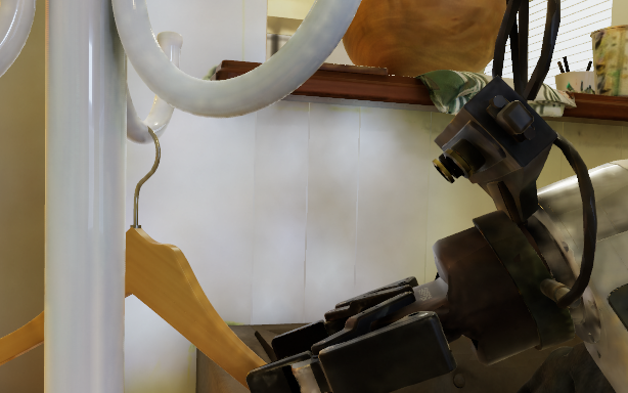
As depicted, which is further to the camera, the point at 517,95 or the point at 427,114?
the point at 427,114

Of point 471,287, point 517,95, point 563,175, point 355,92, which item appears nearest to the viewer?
point 517,95

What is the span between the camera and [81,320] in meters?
0.263

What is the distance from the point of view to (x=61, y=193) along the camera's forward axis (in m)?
0.263

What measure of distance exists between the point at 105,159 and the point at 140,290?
0.384ft

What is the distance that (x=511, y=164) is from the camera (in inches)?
10.60

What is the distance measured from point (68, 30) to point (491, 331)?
0.826ft

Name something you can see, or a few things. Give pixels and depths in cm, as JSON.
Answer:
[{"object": "patterned paper cup", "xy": [620, 57], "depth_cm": 98.5}]

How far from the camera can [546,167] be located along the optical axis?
3.311 ft

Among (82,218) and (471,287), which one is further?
(471,287)

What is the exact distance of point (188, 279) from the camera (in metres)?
0.345

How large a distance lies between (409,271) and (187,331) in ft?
2.065

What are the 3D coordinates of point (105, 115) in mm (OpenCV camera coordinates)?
(-98, -38, 269)

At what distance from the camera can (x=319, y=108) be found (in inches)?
34.36

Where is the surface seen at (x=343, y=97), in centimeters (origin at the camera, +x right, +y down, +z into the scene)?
(4.0, -13.8, 82.3)

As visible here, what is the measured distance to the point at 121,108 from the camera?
0.911 feet

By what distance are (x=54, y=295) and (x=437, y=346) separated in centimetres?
17.9

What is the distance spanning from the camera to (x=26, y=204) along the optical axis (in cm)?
186.8
